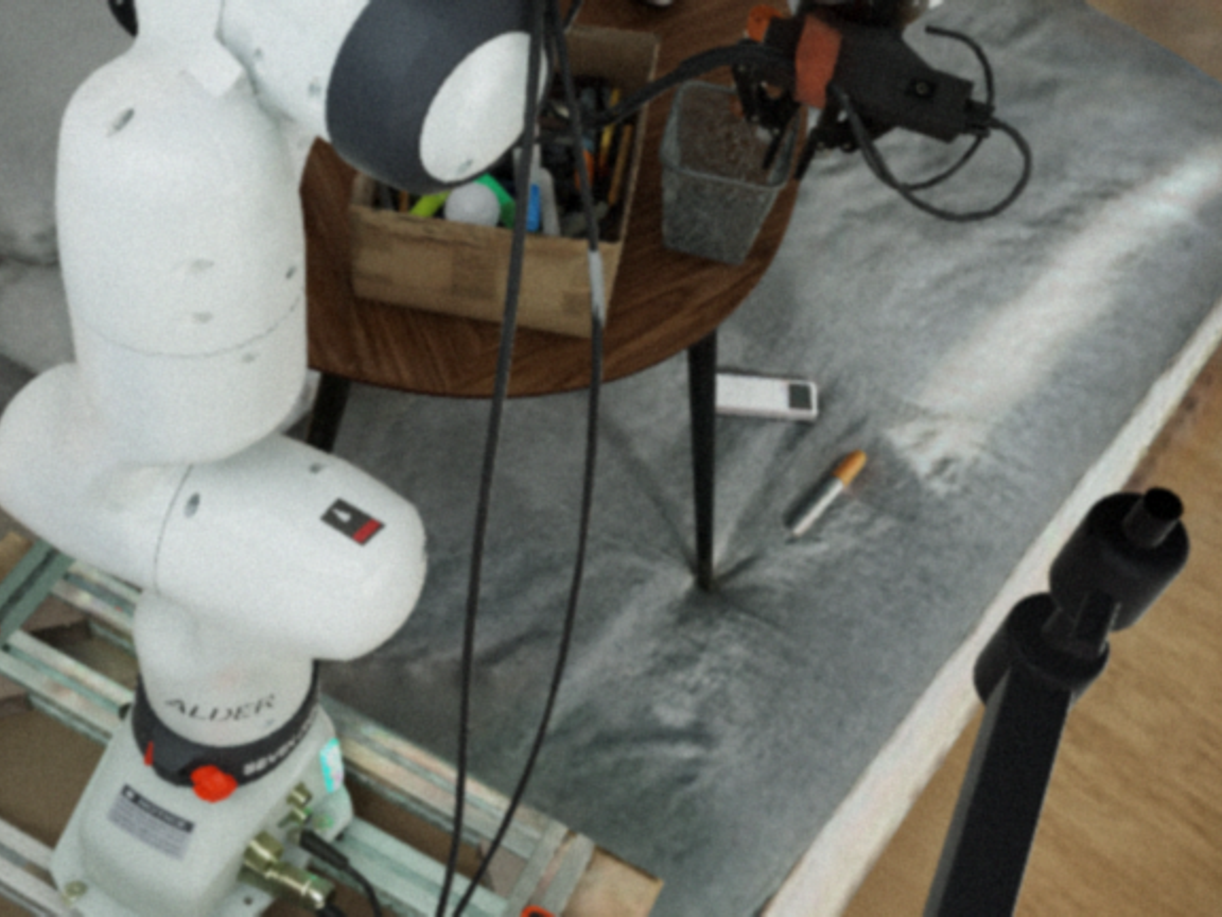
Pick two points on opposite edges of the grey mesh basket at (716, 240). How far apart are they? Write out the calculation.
Real span ≈ 9.4 cm
Edges: (659, 158), (781, 188)
Apparent span = √((781 − 659)² + (188 − 158)²) = 126 px
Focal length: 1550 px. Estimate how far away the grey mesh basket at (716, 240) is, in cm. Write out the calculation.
Depth = focal length × real span ÷ apparent span = 1550 × 9.4 ÷ 126 = 115.6 cm
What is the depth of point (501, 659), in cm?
156.2
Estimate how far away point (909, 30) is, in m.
2.177
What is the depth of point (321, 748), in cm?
106.3
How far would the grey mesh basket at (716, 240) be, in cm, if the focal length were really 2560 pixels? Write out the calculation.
Depth = focal length × real span ÷ apparent span = 2560 × 9.4 ÷ 126 = 191.0 cm
